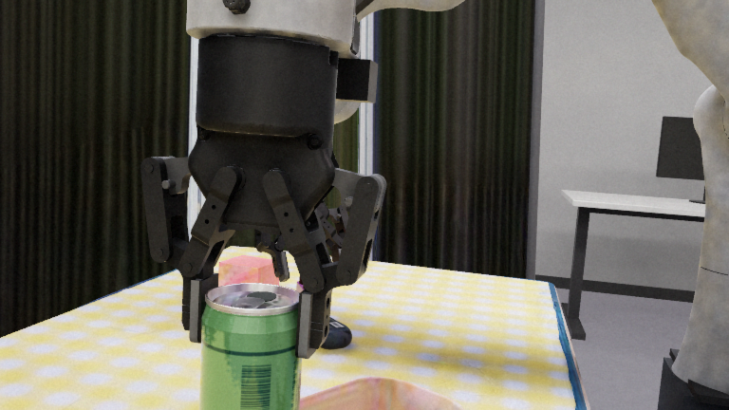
From the camera, how far is the surface at <281, 208>?
Answer:
0.34 m
Could you estimate how far the surface at <318, 79> is from the camera?
Answer:
0.33 m
i need the depth for the surface at <349, 162>
Answer:
1.74 m
distance from camera to the surface at <45, 213>?
Answer:
1.24 m
Give me the direct distance from the surface at <91, 178> to the surface at <58, 62>.
Answer:
0.24 m
From this vantage point, how far off is the surface at <58, 62>?
Answer:
1.23 m
What depth does the camera see the surface at <461, 100> at?
Answer:
1.80 m
